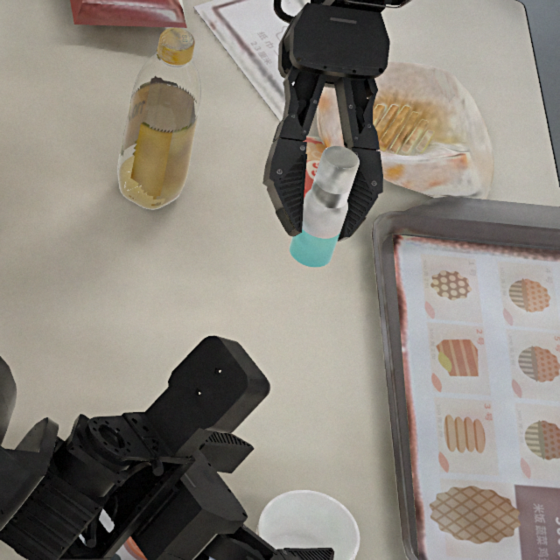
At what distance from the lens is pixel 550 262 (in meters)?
1.783

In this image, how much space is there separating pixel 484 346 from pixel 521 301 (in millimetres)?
72

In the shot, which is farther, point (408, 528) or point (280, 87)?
point (280, 87)

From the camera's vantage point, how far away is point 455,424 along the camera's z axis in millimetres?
1630

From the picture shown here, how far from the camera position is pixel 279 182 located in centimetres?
152.9

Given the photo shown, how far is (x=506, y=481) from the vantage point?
159.9cm

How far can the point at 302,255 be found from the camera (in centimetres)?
155.0

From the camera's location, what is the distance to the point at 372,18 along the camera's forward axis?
1.548 meters

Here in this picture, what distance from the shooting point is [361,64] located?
5.057ft

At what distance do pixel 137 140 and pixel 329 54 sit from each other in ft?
0.732

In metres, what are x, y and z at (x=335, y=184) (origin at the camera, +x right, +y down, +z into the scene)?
(0.044, -0.075, 1.500)

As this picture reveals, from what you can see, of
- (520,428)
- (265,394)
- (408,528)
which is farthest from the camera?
(520,428)

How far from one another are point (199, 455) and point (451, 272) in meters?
0.514

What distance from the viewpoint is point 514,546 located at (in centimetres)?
155.9

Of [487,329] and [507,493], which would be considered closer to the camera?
[507,493]

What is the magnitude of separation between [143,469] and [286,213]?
0.341 meters

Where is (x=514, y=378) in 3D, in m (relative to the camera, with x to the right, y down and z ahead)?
(0.206, 0.086, 1.675)

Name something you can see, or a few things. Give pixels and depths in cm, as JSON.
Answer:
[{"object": "clear tea bottle", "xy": [161, 161], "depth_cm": 168.3}, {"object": "fry", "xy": [398, 118], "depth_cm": 182.3}, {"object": "small bottle", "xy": [313, 246], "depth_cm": 154.0}, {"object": "dark gray serving tray", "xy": [544, 223], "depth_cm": 179.0}]
